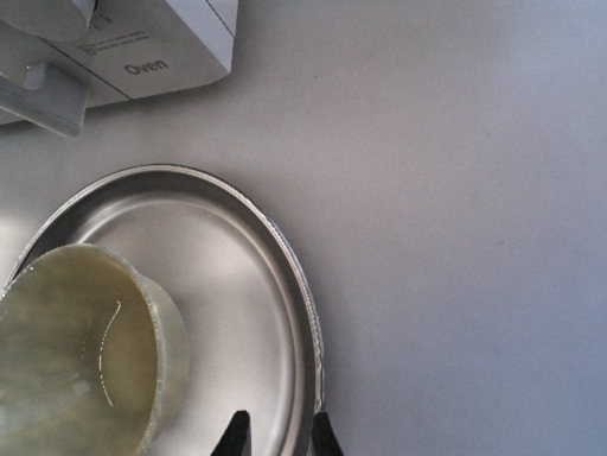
Query: Relative to the camera, is the point at <305, 35> farther off than the point at <478, 413>?
Result: yes
Query: is the camera less than 30 centimeters away from the point at <454, 447>
Result: yes
Query: What's the distance to the point at <149, 216> from the camera position? Measure in centimeters. Just the number.
Result: 24.8
Query: Length of the straight line joining the point at <566, 125> and the point at <415, 384>? Measure in centimeters. Just the number.
Result: 14.7
Query: How far from the camera would you say the point at <415, 384> is? Measure in centimeters. Just the number.
Result: 17.3
Query: Depth estimate for the point at <566, 125>, please. Measure in centimeters. Just the number.
Result: 17.2
